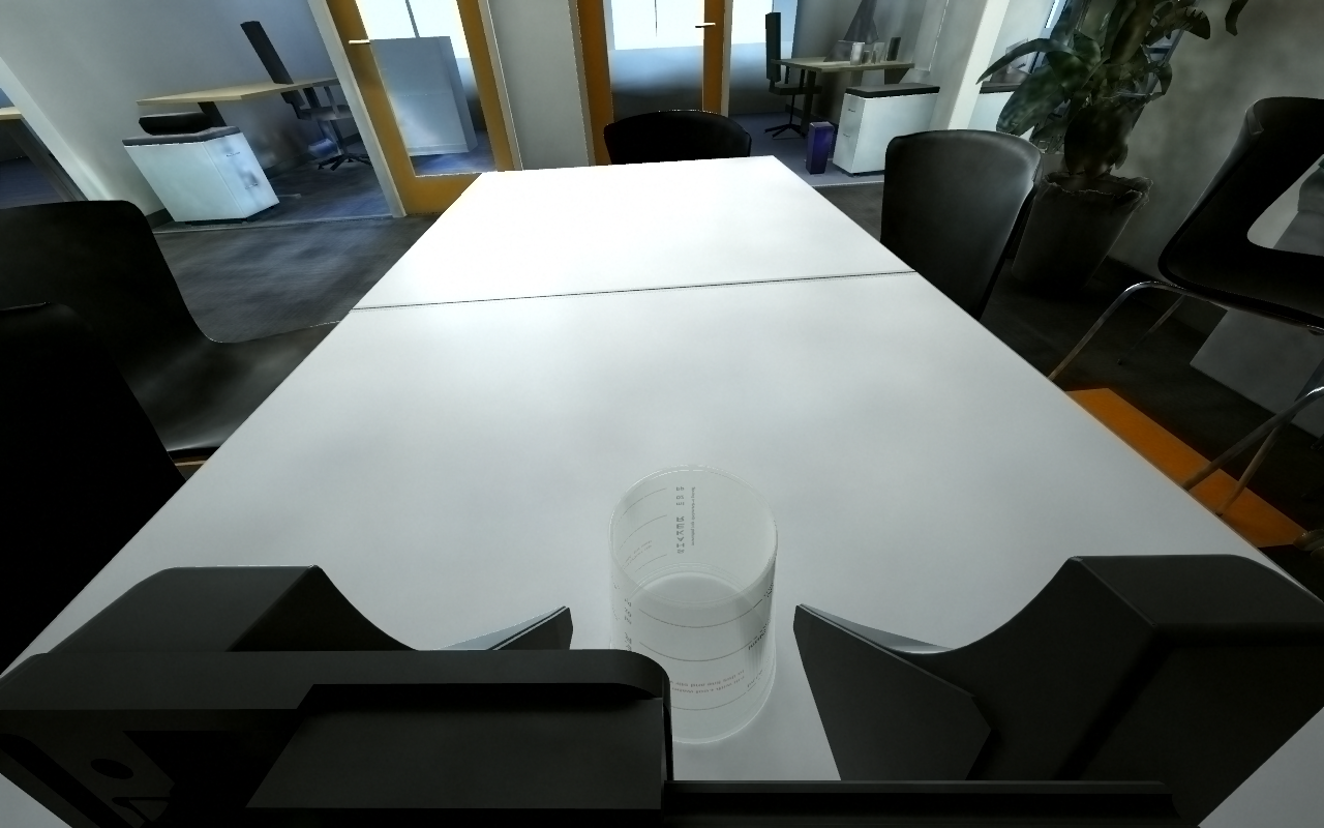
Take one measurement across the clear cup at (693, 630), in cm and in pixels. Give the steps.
True size ≈ 13.4 cm
Endpoints: (693, 463), (693, 744)
Size in pixels = 744 - 463 = 281 px
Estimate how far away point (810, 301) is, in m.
0.576
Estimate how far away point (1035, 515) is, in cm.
31.9
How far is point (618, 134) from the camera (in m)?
1.388
